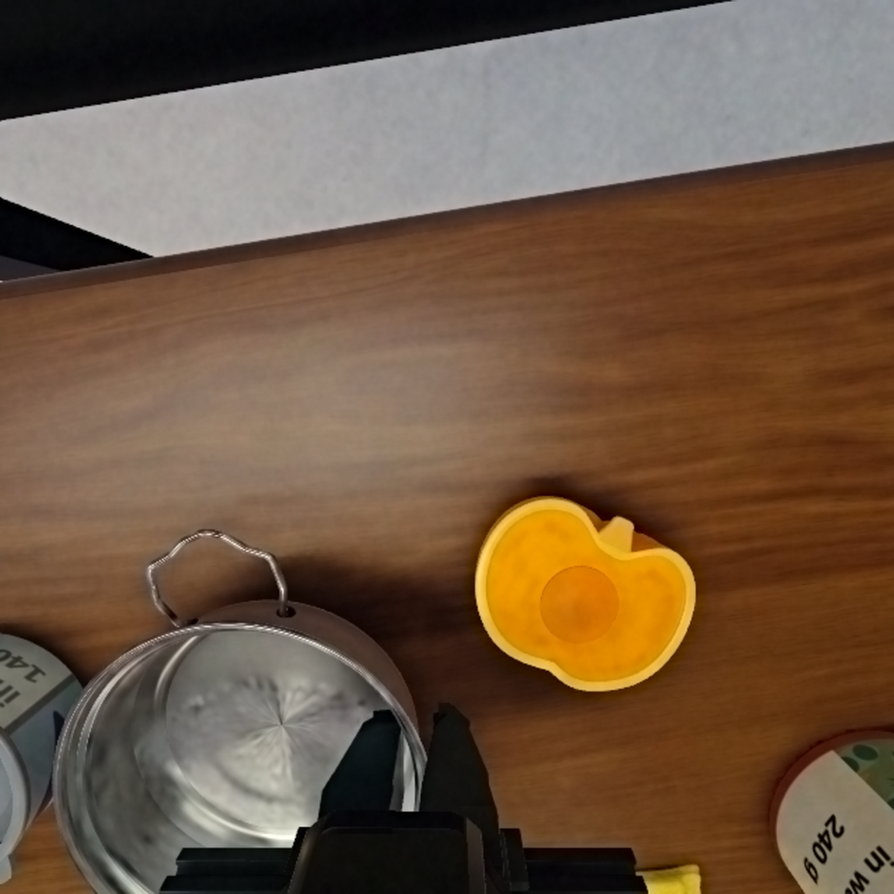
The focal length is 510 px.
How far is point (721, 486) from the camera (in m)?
0.16
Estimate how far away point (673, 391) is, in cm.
15.5
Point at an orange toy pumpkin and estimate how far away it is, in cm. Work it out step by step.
Location: (528, 594)
Edge pixels: (483, 544), (678, 644)
Span in the image = √((678 − 483)² + (644 − 544)²) = 219 px
True span ≈ 6.0 cm
Distance = focal length × true span / span in the image = 510 × 6.0 / 219 = 14.0 cm
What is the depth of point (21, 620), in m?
0.17
